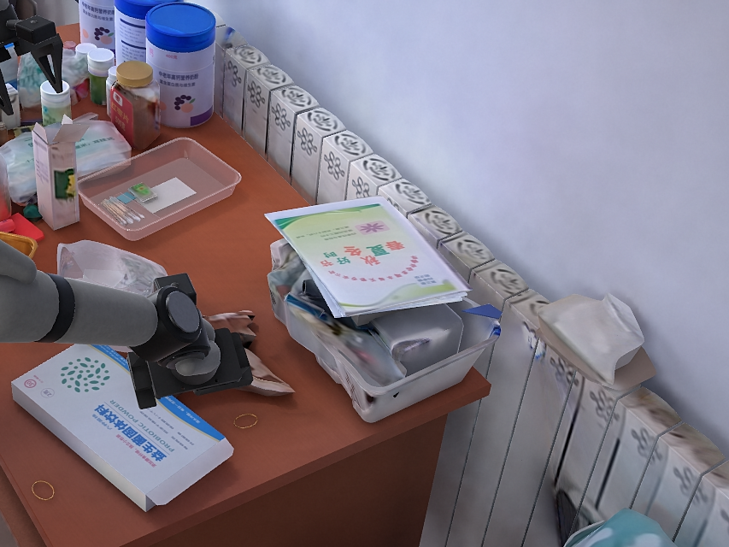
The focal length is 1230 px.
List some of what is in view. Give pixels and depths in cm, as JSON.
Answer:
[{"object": "clear plastic tray", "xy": [208, 172], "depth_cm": 220.8}, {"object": "jar", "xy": [128, 108], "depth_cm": 218.7}, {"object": "open white carton", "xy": [57, 137], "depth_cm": 194.2}, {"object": "blue lidded canister", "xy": [181, 73], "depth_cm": 222.7}]

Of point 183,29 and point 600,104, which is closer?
point 600,104

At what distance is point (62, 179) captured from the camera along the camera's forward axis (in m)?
1.996

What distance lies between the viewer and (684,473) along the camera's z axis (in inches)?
66.25

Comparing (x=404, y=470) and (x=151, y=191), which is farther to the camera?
(x=151, y=191)

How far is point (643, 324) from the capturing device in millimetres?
1795

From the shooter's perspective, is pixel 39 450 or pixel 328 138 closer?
pixel 39 450

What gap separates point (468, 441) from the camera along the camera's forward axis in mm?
2107

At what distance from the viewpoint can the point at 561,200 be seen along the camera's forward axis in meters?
1.854

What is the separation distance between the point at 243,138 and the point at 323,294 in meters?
0.750

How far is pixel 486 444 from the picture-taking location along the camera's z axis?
206.3 centimetres

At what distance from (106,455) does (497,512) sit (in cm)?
75.1

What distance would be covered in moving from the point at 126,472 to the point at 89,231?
1.824 ft

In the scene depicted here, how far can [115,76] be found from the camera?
7.369 feet

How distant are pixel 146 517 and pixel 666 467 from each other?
2.349ft

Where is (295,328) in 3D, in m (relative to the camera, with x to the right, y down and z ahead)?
(-0.102, 0.081, 1.816)

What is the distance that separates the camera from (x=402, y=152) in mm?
2153

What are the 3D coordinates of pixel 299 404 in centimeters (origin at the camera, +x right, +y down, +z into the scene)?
(-9.5, 19.3, 180.7)
